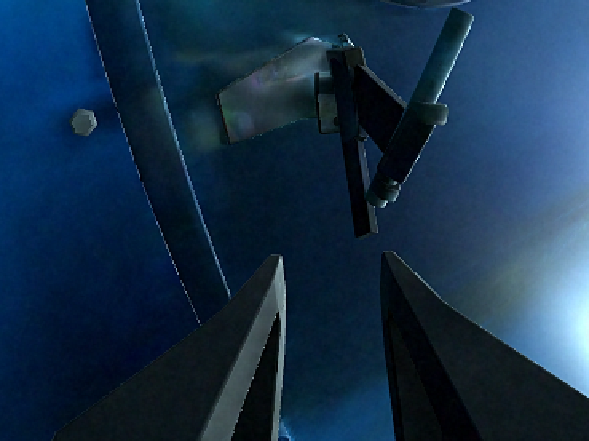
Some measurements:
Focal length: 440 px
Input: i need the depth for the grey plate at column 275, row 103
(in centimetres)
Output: 19.0cm
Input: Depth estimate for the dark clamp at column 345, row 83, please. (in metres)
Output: 0.155m
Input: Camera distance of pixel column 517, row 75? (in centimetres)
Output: 23.0cm
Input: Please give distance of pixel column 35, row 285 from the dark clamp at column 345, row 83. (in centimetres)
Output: 15.3cm
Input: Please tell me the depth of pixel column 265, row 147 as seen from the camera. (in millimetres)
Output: 200mm
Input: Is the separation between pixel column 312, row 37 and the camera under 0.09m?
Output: no
